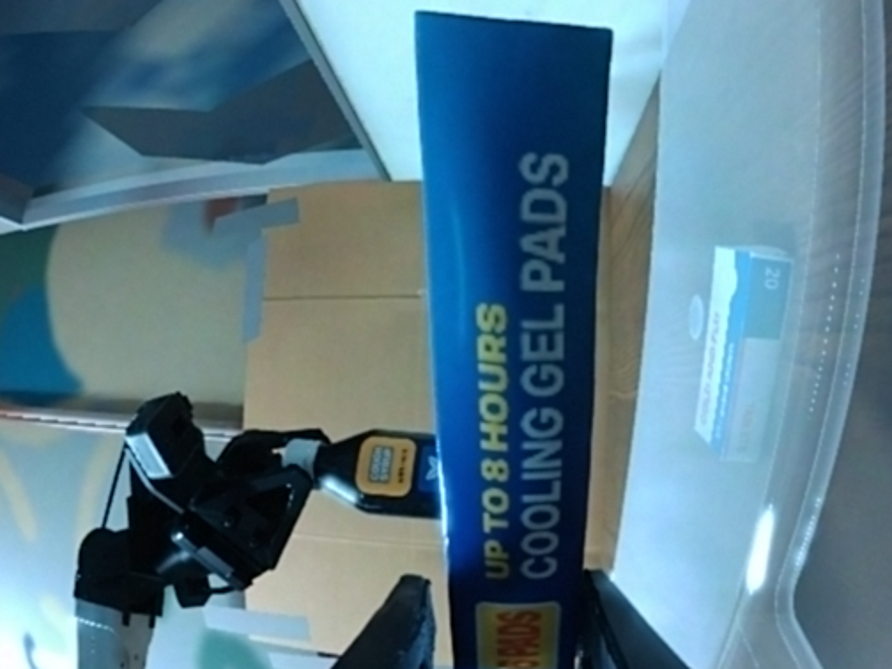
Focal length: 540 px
**Question:** How far is the dark bottle at (388, 478) from the end of the gripper fingers in inches? Just the number.
**Answer:** 8.1

